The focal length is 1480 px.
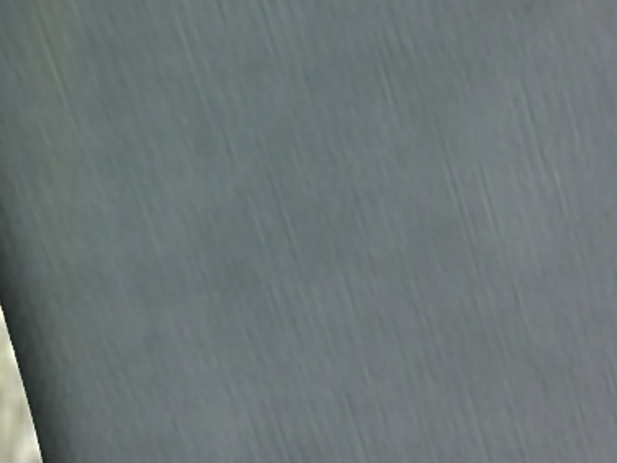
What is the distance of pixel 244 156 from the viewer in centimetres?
14.6

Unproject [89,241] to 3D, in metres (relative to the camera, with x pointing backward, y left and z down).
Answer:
(-0.146, 0.022, 0.001)

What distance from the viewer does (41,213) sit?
14.5 centimetres

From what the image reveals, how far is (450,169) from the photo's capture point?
15.0cm

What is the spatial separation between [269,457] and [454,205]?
3.3 centimetres

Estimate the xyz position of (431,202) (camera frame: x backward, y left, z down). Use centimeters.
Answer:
(-15.1, -1.2, -0.3)

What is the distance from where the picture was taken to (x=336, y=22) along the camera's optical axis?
0.14 meters

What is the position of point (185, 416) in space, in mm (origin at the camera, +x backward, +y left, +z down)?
(-154, 13, 19)

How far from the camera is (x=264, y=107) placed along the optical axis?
0.14m

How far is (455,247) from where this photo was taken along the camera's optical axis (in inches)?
6.03

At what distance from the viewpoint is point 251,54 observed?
0.14 metres

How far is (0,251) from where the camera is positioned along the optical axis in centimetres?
14.5

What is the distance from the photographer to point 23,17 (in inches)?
5.46

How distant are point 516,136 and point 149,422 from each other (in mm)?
48

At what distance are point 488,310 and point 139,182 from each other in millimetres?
39
